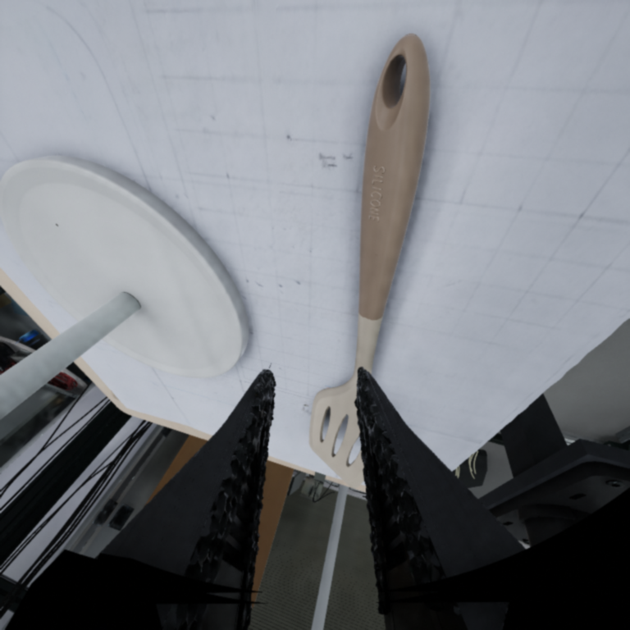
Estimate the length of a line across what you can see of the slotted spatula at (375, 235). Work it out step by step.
Real size ~ 29.2 cm
Edge pixels: (333, 470), (413, 33)
Size in the image = sqrt((413 - 333)**2 + (470 - 33)**2) = 444 px
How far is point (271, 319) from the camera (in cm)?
19.8
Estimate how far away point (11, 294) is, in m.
0.333
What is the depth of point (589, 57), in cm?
8.0
